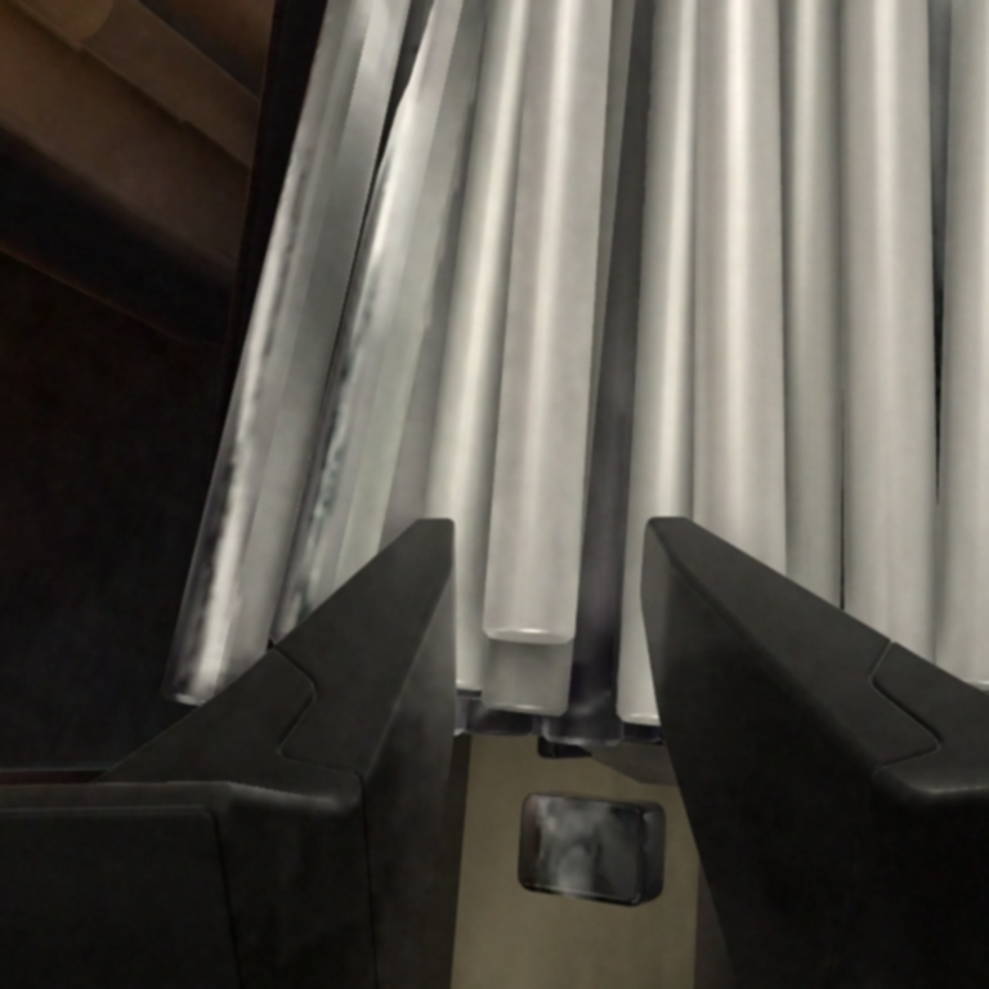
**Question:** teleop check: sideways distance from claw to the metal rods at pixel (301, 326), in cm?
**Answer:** 3.3cm left, approximately.

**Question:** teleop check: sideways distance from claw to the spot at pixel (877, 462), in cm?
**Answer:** 5.1cm right, approximately.

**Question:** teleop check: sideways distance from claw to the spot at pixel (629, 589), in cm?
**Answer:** 1.5cm right, approximately.

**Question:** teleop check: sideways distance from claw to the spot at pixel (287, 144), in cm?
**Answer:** 3.9cm left, approximately.

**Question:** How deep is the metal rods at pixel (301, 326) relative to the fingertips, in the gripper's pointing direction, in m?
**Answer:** About 0.053m along the axis.

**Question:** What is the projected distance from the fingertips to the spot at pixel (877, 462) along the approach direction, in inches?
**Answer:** Still 1.5in.

